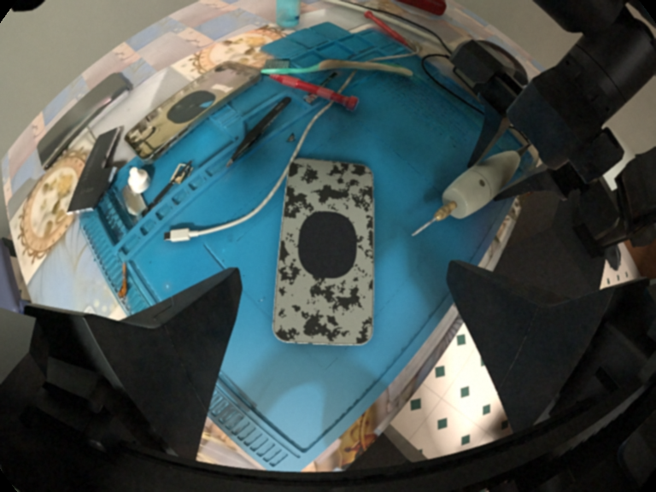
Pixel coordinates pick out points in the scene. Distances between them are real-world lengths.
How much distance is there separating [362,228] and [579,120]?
0.563 ft

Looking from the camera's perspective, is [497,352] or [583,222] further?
[583,222]

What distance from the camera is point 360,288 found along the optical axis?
7.75 inches

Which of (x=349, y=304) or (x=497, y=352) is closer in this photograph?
(x=497, y=352)

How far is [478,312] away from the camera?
0.280 feet

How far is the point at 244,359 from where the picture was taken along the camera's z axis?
180 mm

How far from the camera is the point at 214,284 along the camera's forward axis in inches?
3.31

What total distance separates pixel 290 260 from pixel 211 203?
0.084 m

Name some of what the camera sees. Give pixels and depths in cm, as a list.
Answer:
- white charging cable (173, 237): 18.9 cm
- thick white cable (345, 3): 32.3 cm
- black phone (71, 126): 20.8 cm
- gold phone back housing (225, 84): 24.1 cm

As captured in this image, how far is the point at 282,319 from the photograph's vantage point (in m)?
0.184

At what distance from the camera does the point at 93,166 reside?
0.197 meters

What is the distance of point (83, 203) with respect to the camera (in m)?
0.182

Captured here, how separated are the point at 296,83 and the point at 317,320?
222 mm

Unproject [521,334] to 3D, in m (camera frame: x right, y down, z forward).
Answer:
(0.057, 0.026, 0.064)

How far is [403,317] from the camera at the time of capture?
0.666 ft

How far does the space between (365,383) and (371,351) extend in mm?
25

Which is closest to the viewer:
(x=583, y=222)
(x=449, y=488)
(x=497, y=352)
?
(x=449, y=488)

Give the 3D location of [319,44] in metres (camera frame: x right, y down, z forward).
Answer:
(-0.011, -0.252, 0.278)
